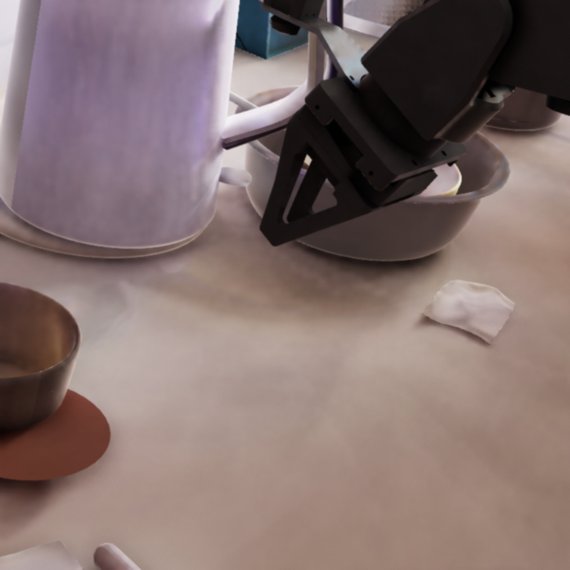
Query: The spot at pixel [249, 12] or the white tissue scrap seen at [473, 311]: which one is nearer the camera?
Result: The white tissue scrap seen at [473, 311].
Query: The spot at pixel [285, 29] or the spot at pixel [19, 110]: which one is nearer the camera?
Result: The spot at pixel [285, 29].
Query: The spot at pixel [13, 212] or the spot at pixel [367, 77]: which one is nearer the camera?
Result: The spot at pixel [367, 77].
